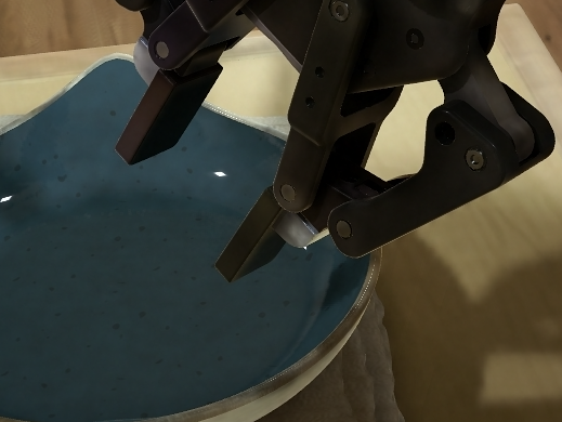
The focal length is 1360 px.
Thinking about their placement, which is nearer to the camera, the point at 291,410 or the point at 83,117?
the point at 291,410

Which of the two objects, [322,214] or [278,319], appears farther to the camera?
[278,319]

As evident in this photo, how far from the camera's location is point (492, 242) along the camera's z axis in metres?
0.557

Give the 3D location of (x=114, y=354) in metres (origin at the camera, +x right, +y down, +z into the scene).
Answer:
(-0.057, 0.049, 0.463)

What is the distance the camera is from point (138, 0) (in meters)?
0.374

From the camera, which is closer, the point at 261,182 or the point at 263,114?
the point at 261,182

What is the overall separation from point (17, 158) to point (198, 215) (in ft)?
0.249

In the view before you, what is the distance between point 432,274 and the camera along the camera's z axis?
1.779 ft

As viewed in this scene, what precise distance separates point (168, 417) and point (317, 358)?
0.058 metres

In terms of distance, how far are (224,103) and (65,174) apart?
9.8 centimetres

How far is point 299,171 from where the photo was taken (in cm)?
35.6

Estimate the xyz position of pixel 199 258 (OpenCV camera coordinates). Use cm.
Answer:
(-3.0, 1.8, 50.5)

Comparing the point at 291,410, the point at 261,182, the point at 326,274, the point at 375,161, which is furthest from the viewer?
the point at 375,161

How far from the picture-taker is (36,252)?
51.0cm

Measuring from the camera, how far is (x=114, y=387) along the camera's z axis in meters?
0.449

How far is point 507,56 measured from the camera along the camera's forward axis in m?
0.646

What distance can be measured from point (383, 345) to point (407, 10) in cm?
20.4

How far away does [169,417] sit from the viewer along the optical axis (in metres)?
0.389

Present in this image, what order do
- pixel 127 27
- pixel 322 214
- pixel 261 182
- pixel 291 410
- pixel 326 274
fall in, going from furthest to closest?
pixel 127 27, pixel 261 182, pixel 326 274, pixel 291 410, pixel 322 214

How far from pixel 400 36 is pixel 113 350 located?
187mm

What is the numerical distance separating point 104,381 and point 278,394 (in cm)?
6.7

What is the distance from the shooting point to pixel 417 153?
1.947 ft

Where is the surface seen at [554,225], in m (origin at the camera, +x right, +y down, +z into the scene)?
(0.114, 0.006, 0.566)
